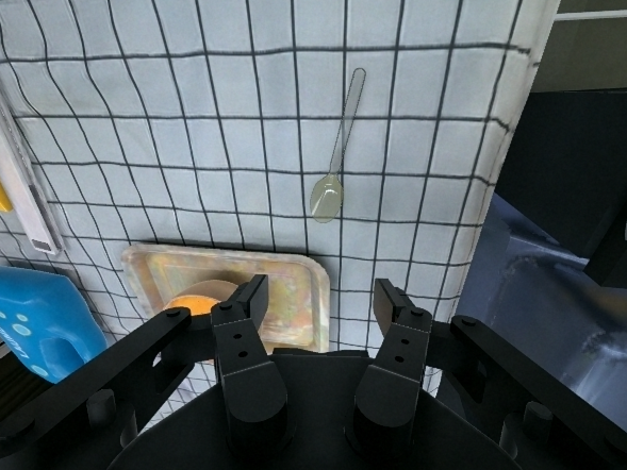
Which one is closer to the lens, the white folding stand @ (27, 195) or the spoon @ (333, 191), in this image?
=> spoon
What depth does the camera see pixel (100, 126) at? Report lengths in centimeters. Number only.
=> 26.0
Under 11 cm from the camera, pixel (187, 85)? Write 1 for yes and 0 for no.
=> 0
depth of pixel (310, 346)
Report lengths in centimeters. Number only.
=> 35.9
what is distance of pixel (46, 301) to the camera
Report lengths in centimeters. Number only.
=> 34.4
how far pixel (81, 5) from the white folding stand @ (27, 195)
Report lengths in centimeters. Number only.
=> 21.5
